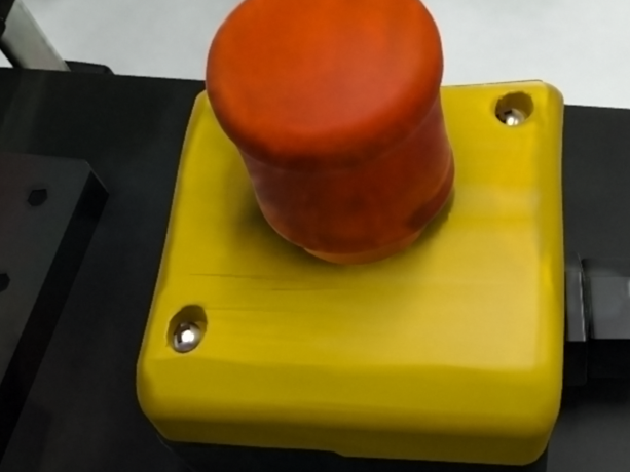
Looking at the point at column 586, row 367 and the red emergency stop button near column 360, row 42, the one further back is the point at column 586, row 367.
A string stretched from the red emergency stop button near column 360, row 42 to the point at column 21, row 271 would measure 139 millimeters.
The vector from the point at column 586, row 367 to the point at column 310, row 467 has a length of 60 millimeters.
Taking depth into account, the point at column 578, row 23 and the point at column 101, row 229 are 266 millimeters apart.
